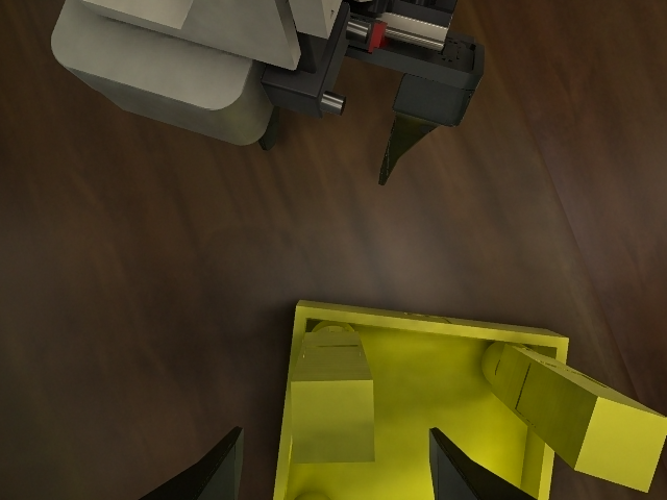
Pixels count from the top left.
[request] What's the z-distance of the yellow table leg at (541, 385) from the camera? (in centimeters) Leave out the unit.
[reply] 22.9
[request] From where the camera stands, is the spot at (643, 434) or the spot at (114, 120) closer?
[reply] spot at (643, 434)
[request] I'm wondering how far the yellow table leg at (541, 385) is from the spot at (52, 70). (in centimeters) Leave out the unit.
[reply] 34.5
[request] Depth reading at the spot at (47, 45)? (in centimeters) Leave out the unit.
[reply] 31.0
